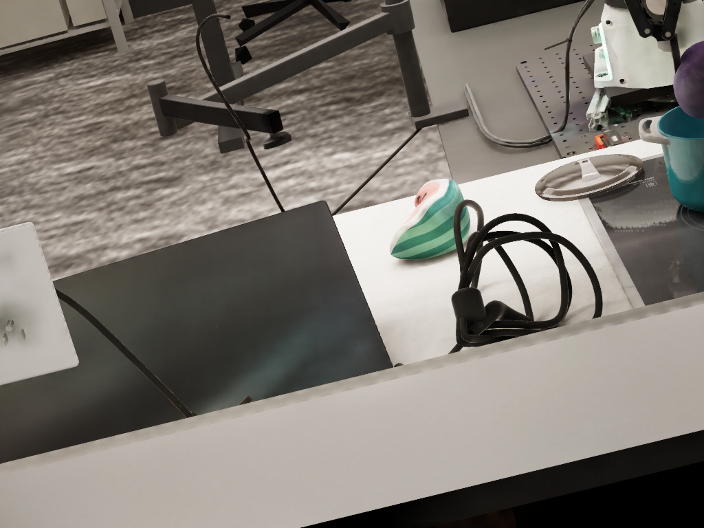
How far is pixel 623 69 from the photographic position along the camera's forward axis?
2386mm

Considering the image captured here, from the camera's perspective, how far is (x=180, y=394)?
1.560 meters

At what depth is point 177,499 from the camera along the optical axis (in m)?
1.372

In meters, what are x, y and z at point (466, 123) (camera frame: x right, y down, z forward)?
(0.158, -0.195, 2.560)

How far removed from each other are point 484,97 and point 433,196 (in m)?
0.871

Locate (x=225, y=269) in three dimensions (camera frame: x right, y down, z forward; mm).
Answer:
(-113, 5, 1659)

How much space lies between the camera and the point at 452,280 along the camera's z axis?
1741 mm

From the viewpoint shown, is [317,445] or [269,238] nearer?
[317,445]

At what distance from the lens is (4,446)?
5.078ft

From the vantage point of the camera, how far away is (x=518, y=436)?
1369 millimetres

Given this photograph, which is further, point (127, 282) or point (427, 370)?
point (127, 282)

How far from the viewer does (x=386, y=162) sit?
8.299 ft

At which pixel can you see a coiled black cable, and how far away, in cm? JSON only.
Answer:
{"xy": [467, 307], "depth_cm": 155.1}

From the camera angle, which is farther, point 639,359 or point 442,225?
point 442,225

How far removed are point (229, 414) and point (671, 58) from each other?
46.16 inches

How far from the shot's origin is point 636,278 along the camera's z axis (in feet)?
5.358

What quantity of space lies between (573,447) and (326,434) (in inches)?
7.23

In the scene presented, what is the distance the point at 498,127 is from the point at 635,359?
1188mm
